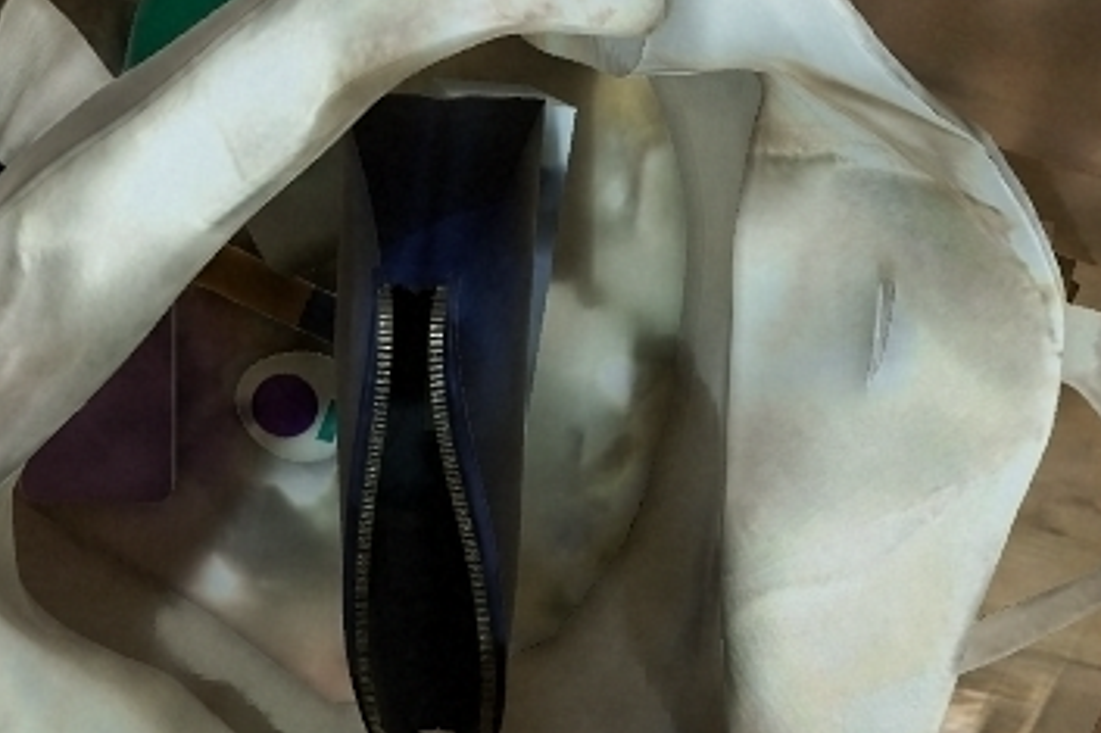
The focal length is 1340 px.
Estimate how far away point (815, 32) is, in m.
0.248
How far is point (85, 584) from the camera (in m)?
0.456
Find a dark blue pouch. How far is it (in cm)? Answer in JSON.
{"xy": [403, 241], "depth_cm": 31.2}
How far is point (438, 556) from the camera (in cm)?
46.3
